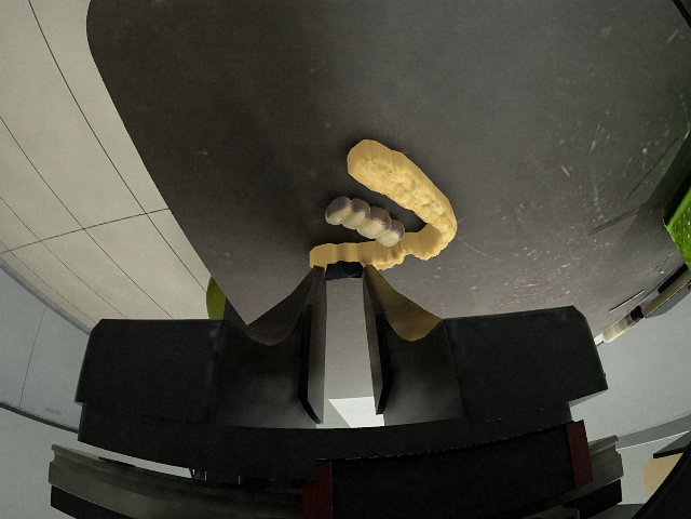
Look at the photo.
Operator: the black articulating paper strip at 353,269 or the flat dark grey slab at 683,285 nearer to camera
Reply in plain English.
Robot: Depth-wise, of the black articulating paper strip at 353,269 and the flat dark grey slab at 683,285, the nearer is the black articulating paper strip.
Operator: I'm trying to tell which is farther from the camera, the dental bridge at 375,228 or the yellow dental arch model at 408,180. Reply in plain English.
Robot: Of the pair the dental bridge at 375,228 and the yellow dental arch model at 408,180, the one farther out is the dental bridge.
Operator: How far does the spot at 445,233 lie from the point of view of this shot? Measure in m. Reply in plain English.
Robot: Relative to the camera, the spot at 445,233 sits at a depth of 0.13 m.
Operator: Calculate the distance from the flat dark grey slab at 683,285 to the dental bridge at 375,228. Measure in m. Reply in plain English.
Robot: The direct distance between the flat dark grey slab at 683,285 and the dental bridge at 375,228 works out to 0.32 m.
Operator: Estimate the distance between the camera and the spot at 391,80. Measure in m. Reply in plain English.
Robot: From where the picture was taken, the spot at 391,80 is about 0.09 m away.
